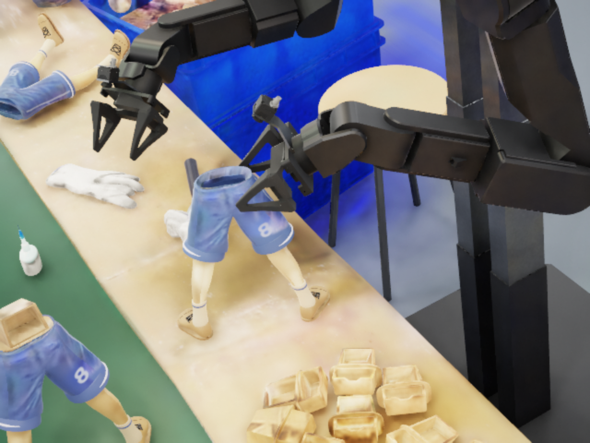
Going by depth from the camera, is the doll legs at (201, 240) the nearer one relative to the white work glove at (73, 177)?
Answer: yes
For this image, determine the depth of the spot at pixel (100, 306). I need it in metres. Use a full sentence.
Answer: From the viewpoint of this photo, the spot at pixel (100, 306) is 1.95 meters away.
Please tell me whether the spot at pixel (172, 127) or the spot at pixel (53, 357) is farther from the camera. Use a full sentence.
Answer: Of the pair the spot at pixel (172, 127) and the spot at pixel (53, 357), the one farther out is the spot at pixel (172, 127).
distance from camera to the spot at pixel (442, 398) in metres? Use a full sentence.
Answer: From the look of it, the spot at pixel (442, 398) is 1.68 meters from the camera.
